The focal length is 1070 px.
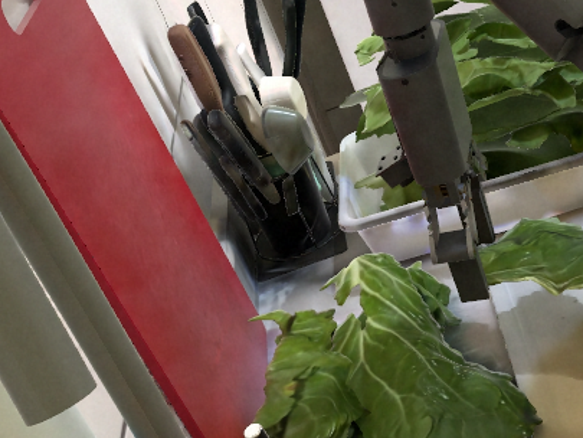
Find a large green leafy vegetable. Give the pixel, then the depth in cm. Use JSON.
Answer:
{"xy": [572, 264], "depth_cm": 82.8}

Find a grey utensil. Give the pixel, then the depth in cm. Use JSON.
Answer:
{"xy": [282, 136], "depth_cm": 107.6}

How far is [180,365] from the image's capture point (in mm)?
772

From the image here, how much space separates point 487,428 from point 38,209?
21.32 inches

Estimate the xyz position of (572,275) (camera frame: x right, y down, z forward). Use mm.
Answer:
(216, 44, 820)

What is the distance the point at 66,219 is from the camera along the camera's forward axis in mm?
675

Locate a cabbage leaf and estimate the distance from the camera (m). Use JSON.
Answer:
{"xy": [409, 365], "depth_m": 0.856}

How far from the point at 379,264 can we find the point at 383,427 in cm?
17.7

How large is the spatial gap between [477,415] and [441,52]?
0.892ft

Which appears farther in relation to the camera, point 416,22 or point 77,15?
point 77,15

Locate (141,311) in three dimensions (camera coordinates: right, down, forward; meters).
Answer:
(-0.103, 0.064, 0.737)

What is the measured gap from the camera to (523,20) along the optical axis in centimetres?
69.0

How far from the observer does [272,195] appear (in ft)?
3.690

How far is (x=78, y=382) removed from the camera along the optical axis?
0.649ft

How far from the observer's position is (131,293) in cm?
73.3

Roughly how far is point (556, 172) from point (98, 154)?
441 millimetres

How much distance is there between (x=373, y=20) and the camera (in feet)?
2.532

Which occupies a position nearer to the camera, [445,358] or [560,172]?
[445,358]

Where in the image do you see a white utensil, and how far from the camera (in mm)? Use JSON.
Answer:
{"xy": [284, 95], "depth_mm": 1127}

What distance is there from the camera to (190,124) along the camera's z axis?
1069mm

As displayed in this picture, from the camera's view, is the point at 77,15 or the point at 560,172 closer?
the point at 77,15
